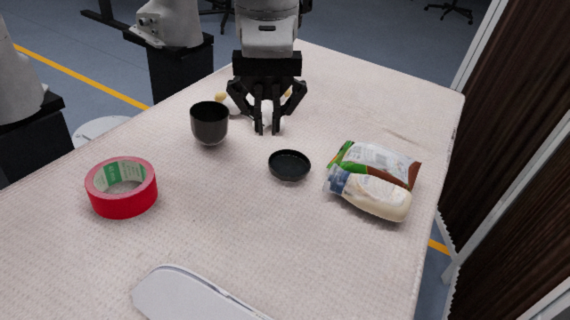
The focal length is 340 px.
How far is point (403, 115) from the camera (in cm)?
87.7
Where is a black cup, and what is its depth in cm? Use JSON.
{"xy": [204, 129], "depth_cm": 64.1}
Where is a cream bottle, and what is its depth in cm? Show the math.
Location: (388, 196)
Opposite edges: (345, 183), (409, 209)
Apparent size = sqrt((409 - 345)**2 + (209 - 183)**2) = 69 px
Actual size ~ 11.1 cm
Distance from the camera = focal length * actual size / apparent size = 340 * 11.1 / 69 = 54.7 cm
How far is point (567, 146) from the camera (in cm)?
84.5
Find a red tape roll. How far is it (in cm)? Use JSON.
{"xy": [101, 201], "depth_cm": 49.5}
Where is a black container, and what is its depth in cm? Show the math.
Location: (289, 160)
Opposite edges: (268, 166), (310, 166)
Apparent size = 310 - 268 = 42 px
Actual size ~ 8.2 cm
Distance from the camera = focal length * actual size / apparent size = 340 * 8.2 / 42 = 66.4 cm
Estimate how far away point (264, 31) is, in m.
0.424
